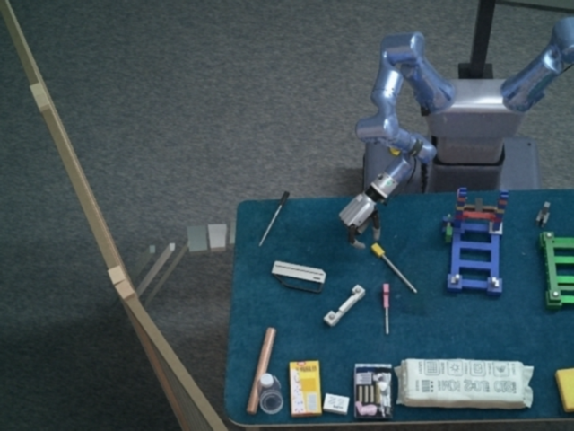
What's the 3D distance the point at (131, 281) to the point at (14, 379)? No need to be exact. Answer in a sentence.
In the real scene, the point at (131, 281) and the point at (14, 379) are separated by 0.6 metres, point to point.
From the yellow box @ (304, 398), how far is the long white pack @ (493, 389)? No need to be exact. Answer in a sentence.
The yellow box @ (304, 398) and the long white pack @ (493, 389) sit about 0.5 metres from each other.
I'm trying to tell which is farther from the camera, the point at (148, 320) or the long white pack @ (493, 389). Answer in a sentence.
Measured from the camera, the farther of the point at (148, 320) and the long white pack @ (493, 389) is the long white pack @ (493, 389).
